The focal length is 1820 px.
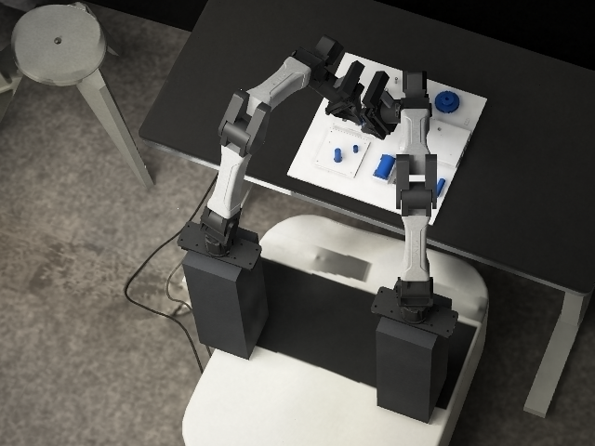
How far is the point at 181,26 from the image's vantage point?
562.1 centimetres

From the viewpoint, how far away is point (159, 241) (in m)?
5.29

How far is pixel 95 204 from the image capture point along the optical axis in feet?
17.58

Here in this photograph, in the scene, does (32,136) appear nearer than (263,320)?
No

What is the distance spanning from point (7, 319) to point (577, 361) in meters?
1.61

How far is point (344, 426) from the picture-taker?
467.8 centimetres

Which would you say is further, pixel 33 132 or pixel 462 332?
pixel 33 132

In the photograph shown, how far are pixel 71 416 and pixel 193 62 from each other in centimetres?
108.6

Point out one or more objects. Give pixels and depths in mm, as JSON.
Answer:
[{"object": "wide blue cylinder", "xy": [384, 163], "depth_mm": 4451}, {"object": "stool", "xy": [79, 67], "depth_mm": 5048}, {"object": "large blue gear", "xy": [442, 99], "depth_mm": 4543}]

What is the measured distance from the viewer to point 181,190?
5.37m

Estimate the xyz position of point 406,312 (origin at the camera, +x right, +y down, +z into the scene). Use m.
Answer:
(0.254, 0.209, 4.238)

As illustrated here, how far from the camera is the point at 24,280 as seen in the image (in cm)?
525.2

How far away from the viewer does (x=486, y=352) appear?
5082 mm

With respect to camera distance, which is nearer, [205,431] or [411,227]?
[411,227]

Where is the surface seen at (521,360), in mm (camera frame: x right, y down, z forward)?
(622, 384, 5066)

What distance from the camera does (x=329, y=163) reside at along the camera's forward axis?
4486 mm

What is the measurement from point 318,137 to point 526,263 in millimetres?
613

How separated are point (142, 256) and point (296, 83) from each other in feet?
4.09
